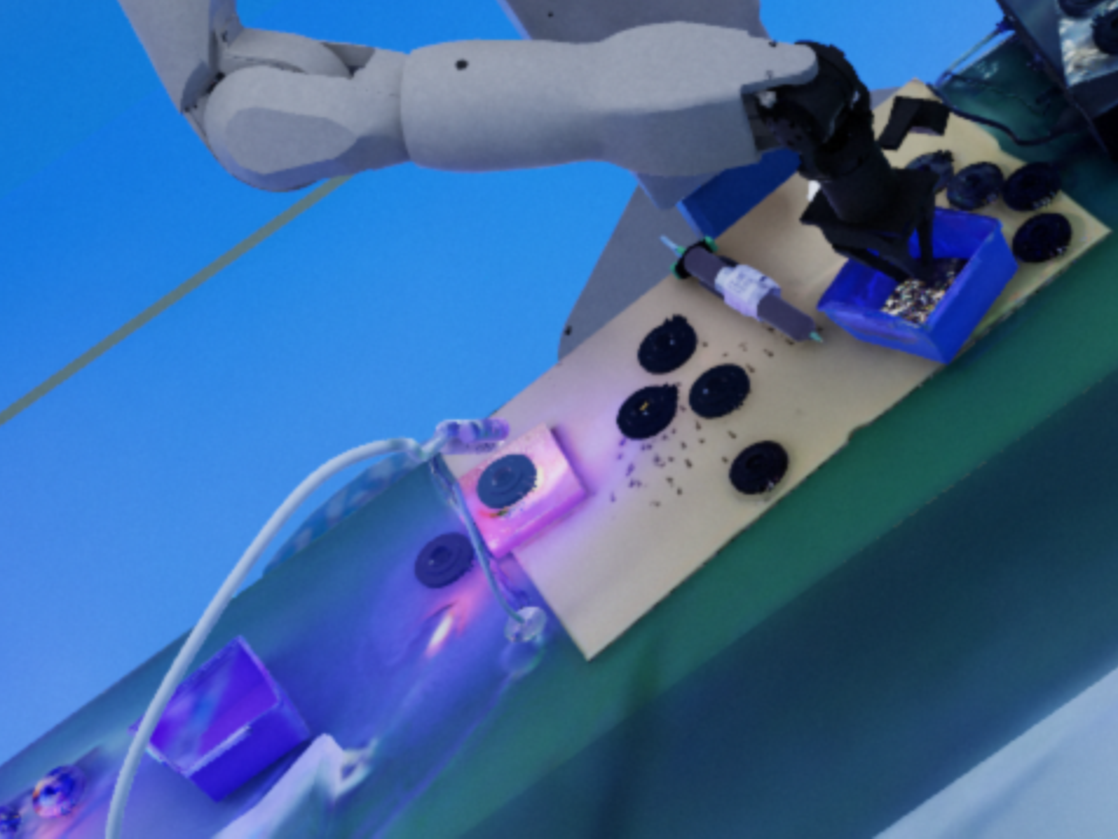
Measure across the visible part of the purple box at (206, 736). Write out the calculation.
Real size ≈ 11.0 cm
Edge pixels: (167, 766), (276, 684)
Size in the image = √((276 − 167)² + (766 − 684)²) = 136 px
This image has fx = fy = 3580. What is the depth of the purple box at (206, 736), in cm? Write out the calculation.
Depth = focal length × real size / size in the image = 3580 × 11.0 / 136 = 289.6 cm
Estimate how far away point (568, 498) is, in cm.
295.6
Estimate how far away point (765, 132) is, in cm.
283.5
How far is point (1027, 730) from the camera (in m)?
2.60
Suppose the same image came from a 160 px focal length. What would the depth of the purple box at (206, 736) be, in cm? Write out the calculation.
Depth = focal length × real size / size in the image = 160 × 11.0 / 136 = 12.9 cm
